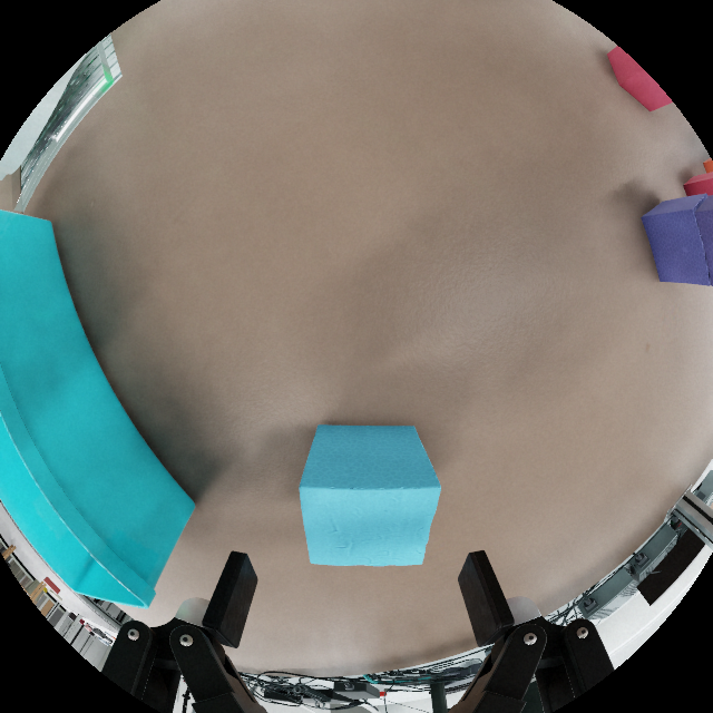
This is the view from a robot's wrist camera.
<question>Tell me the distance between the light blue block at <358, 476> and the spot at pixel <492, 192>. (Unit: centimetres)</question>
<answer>17.1 centimetres</answer>
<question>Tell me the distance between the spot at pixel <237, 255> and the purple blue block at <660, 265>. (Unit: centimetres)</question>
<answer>33.1 centimetres</answer>
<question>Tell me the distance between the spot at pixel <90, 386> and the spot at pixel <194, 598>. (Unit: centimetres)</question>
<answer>17.1 centimetres</answer>
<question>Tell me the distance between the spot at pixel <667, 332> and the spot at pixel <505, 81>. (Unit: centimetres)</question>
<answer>26.2 centimetres</answer>
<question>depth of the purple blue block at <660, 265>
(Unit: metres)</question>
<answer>0.129 metres</answer>
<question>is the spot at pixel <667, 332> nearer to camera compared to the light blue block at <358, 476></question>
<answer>no</answer>
